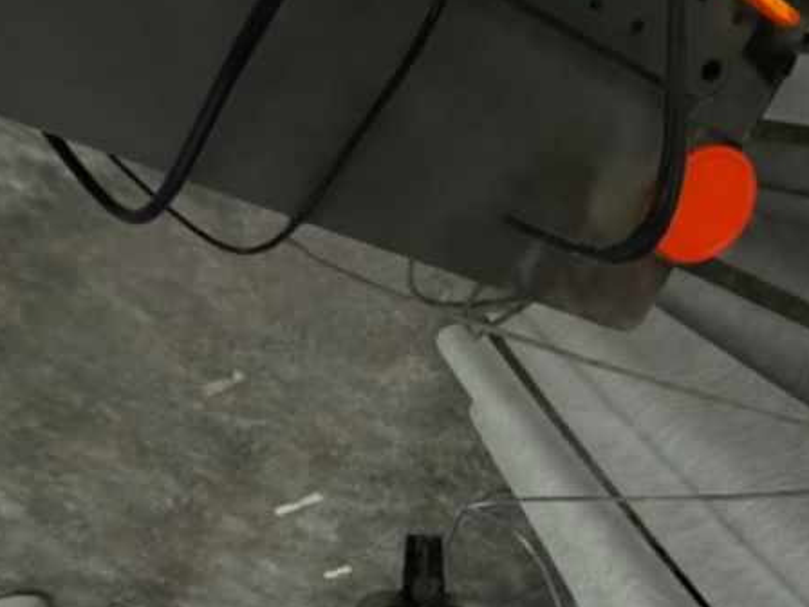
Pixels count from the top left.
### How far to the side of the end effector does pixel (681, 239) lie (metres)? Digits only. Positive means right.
0.156

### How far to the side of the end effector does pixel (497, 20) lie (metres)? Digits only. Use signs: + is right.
0.036

